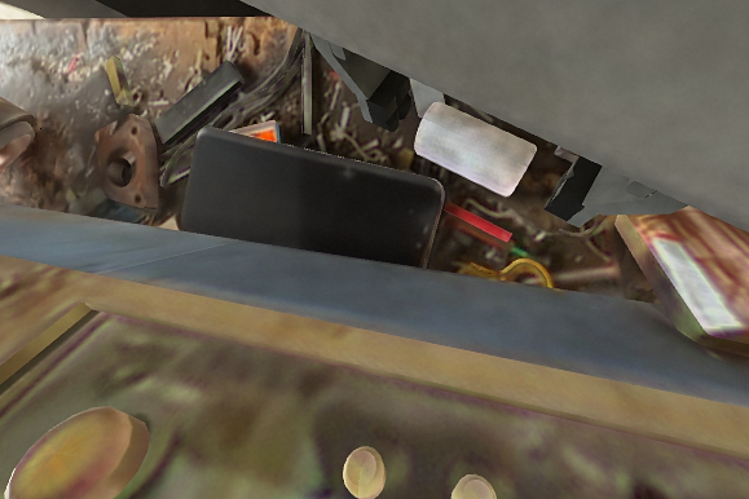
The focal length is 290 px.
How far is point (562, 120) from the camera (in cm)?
6.2
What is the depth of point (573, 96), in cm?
5.6
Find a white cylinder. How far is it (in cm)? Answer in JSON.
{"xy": [453, 137], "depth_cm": 14.0}
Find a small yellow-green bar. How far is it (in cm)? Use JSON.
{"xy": [117, 78], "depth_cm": 20.6}
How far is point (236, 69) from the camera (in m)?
0.191
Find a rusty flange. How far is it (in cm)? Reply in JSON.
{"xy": [109, 145], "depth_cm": 20.4}
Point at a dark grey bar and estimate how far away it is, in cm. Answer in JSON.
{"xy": [185, 110], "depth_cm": 19.6}
